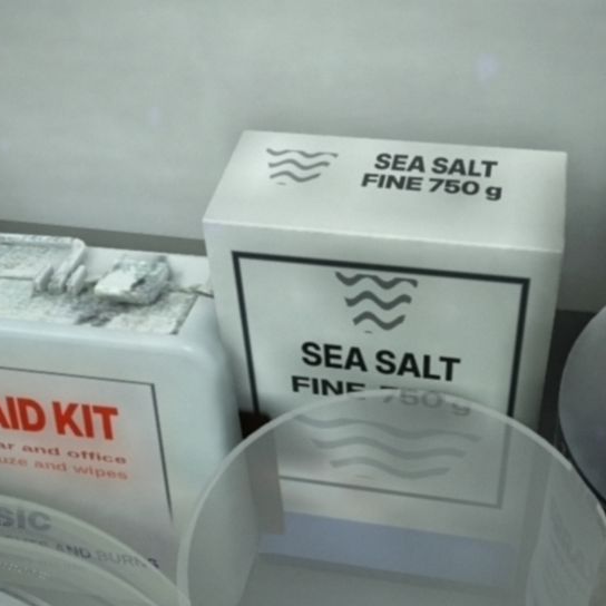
Euclidean distance the white sea salt box at (349, 245) to point (501, 153): 5.8 cm
the white sea salt box at (349, 245) z distance from camera: 27.4 cm
measured depth of point (596, 128): 32.0 cm
point (501, 153) depth from viewpoint: 29.5 cm
